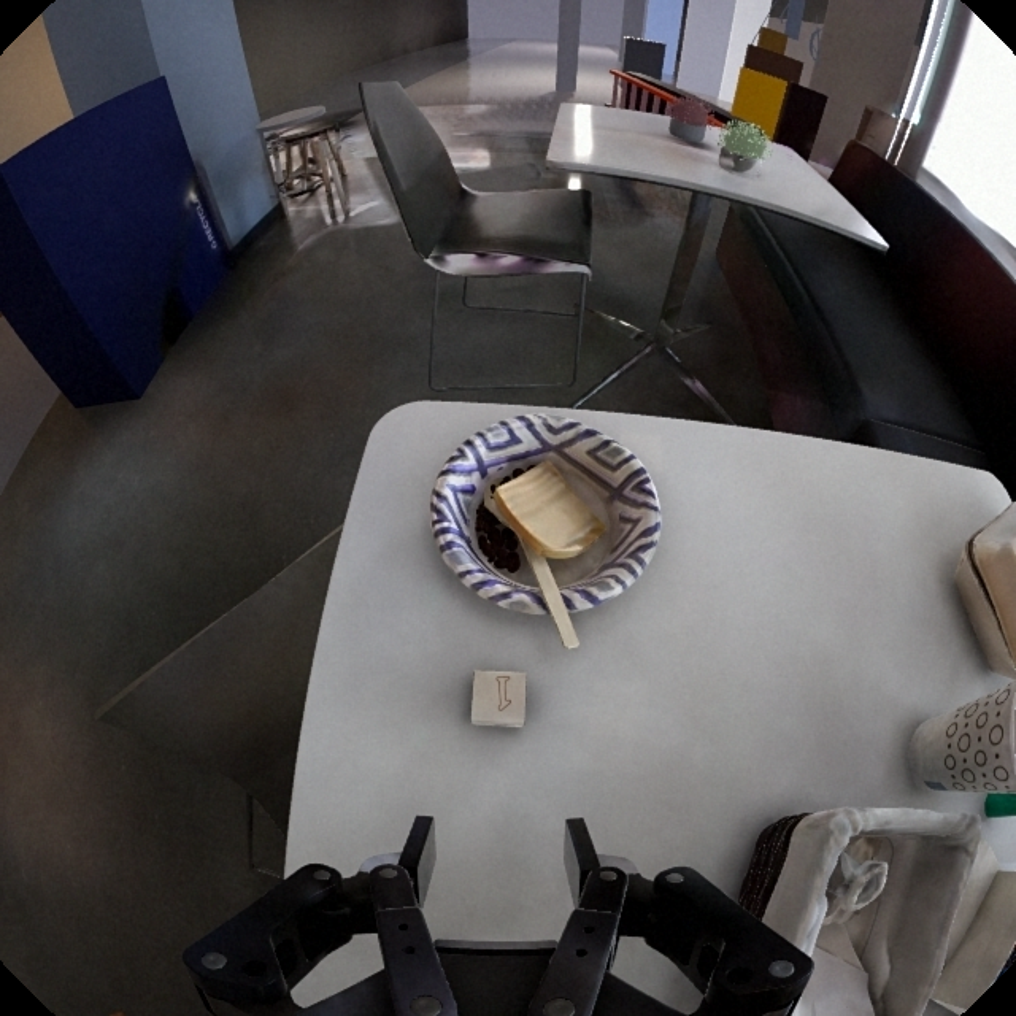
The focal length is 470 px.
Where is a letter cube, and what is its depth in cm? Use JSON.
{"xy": [488, 707], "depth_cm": 24.4}
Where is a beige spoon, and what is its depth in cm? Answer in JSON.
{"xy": [554, 608], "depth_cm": 26.2}
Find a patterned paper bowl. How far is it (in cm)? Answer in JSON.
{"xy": [511, 448], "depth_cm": 34.3}
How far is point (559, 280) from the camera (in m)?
1.730
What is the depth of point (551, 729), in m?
0.265
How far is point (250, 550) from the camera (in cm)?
112.5
